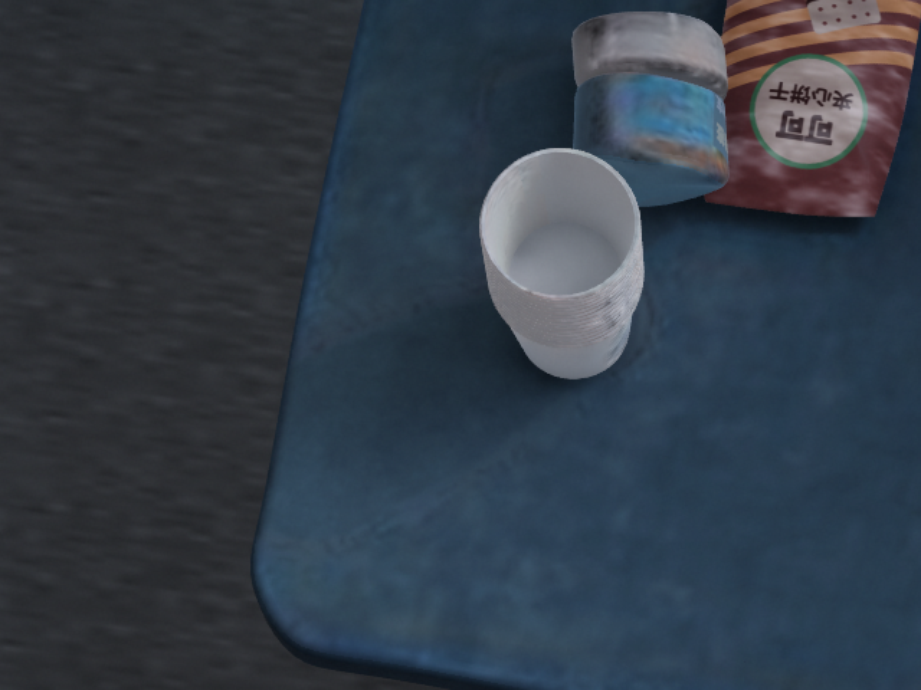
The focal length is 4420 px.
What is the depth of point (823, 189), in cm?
216.3
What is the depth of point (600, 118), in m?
2.133
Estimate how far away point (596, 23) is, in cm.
215.3
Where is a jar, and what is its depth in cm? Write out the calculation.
Position in the image: (646, 124)
Edges: (574, 139), (726, 139)
Apparent span = 726 − 574 = 152 px
True span ≈ 7.4 cm
Depth = focal length × true span / apparent span = 4420 × 7.4 / 152 = 215.2 cm
